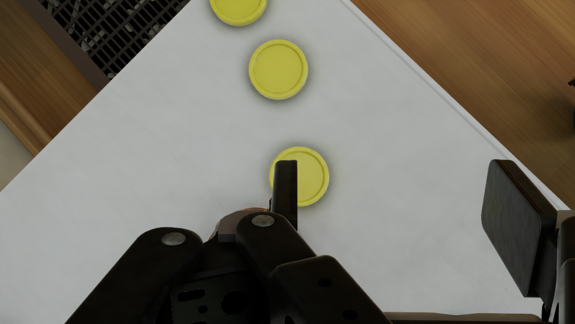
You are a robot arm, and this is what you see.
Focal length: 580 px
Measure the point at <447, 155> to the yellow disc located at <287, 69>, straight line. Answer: That's roughly 9.7 cm.
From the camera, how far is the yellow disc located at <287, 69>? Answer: It's about 31.1 cm away.
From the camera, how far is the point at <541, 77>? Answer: Depth: 92.5 cm.
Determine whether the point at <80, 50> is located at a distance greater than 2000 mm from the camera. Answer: No.
